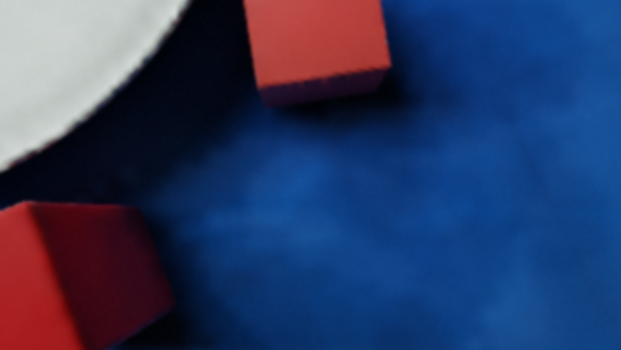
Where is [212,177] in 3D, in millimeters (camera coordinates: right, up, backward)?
(-26, -1, -157)

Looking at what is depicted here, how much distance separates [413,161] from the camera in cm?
15.7

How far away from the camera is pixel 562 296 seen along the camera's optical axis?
154 millimetres

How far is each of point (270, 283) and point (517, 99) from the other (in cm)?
8.2

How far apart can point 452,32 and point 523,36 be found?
0.74 inches

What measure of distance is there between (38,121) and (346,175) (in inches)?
3.17

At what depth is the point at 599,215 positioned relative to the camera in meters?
0.156

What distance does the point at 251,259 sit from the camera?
155mm

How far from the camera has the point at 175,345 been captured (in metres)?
0.153

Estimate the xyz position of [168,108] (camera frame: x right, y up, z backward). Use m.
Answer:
(-0.038, 0.017, -0.158)

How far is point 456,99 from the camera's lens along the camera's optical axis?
6.25 inches

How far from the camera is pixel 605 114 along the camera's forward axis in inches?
6.23

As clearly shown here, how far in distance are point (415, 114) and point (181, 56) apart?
0.212 feet

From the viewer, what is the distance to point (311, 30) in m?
0.133
